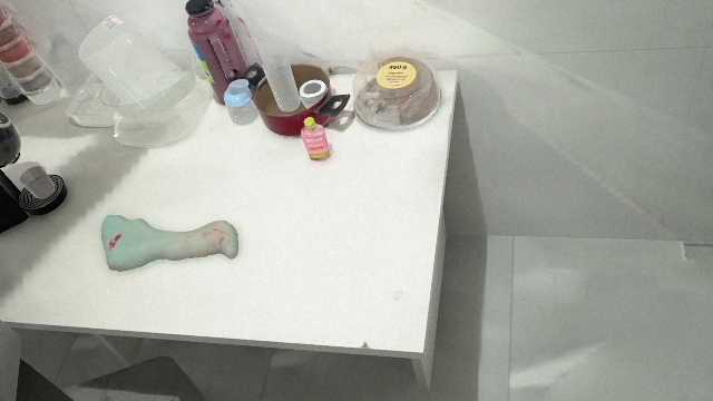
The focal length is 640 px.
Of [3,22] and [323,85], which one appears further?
[3,22]

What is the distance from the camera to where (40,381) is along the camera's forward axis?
1327 mm

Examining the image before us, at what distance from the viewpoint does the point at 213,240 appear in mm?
1280

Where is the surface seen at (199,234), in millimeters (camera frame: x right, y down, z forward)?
(-314, 68, 1292)

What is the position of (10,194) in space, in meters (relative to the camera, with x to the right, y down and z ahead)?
(-0.779, -0.014, 1.449)

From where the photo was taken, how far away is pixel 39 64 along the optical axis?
5.530 ft

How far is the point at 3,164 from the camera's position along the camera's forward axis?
1343mm

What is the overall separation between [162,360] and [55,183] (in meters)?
0.509

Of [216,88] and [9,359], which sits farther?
[216,88]

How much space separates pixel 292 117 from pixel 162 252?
1.301 feet

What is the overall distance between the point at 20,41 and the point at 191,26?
0.507m

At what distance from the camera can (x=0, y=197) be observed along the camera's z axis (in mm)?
1388

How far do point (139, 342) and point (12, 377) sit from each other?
0.765 m

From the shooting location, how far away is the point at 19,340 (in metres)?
1.259

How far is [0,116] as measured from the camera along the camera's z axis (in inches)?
52.24

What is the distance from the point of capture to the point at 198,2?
55.86 inches

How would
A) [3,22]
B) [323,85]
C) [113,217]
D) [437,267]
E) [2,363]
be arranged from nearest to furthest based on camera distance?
[2,363] < [113,217] < [323,85] < [3,22] < [437,267]
